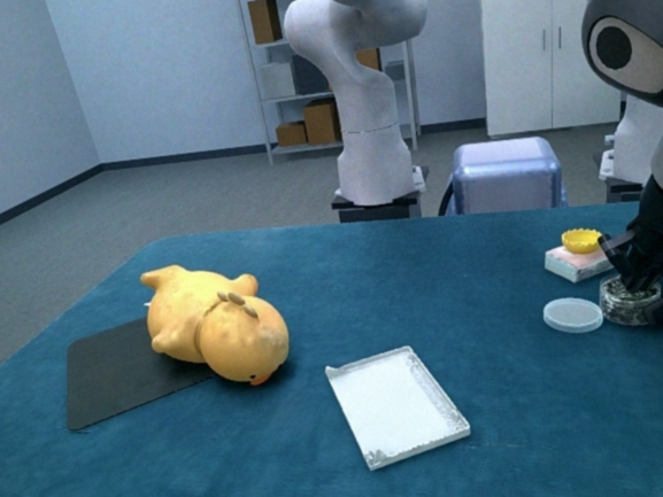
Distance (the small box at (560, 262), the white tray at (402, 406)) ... 0.314 m
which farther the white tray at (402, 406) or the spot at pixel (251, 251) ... the spot at pixel (251, 251)
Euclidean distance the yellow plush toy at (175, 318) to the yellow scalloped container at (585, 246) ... 0.504 m
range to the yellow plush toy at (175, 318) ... 0.609 m
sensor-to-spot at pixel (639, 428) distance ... 0.461 m
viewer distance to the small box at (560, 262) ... 0.700 m
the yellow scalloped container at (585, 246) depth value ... 0.681 m
